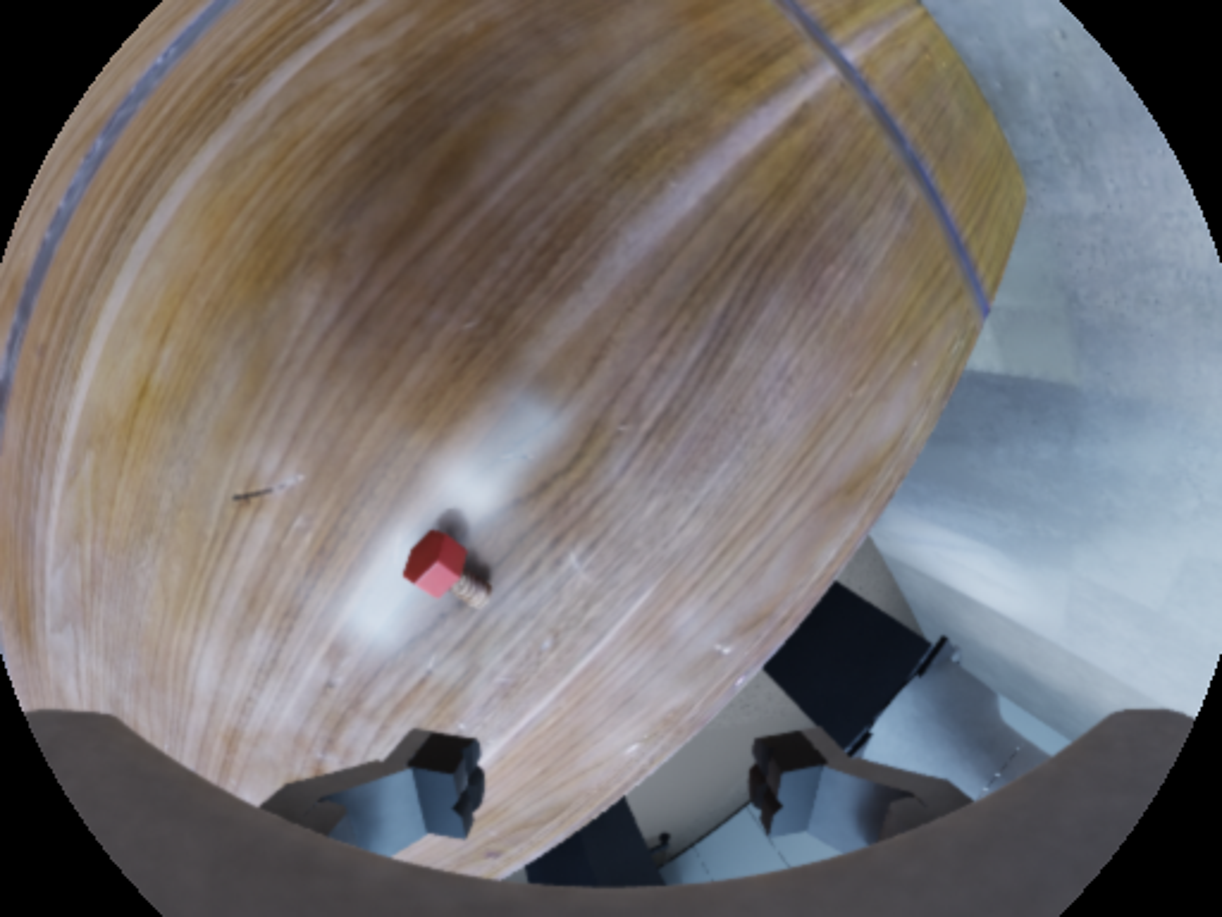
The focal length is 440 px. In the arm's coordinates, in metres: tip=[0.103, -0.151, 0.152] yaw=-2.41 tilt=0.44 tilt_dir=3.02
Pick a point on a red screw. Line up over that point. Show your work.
Red screw: at (428, 562)
Spot straight below the gripper: (536, 556)
Offset right in the image ≈ -0.042 m
Offset up in the image ≈ 0.012 m
Image right, in the arm's axes = (cos(yaw), sin(yaw)) = (cos(-2.41), sin(-2.41)) = (-0.744, -0.668)
Image up, in the arm's axes = (-sin(yaw), cos(yaw)) = (0.668, -0.744)
Move = offset right × image right + offset up × image up = -0.042 × (-0.744, -0.668) + 0.012 × (0.668, -0.744) = (0.039, 0.019) m
Target = tip + move = (0.103, -0.151) + (0.039, 0.019) = (0.142, -0.132) m
Distance to move = √(0.039² + 0.019²) = 0.043 m
Lined up to begin with (within 0.02 m)? 0.043 ≥ 0.02, so no
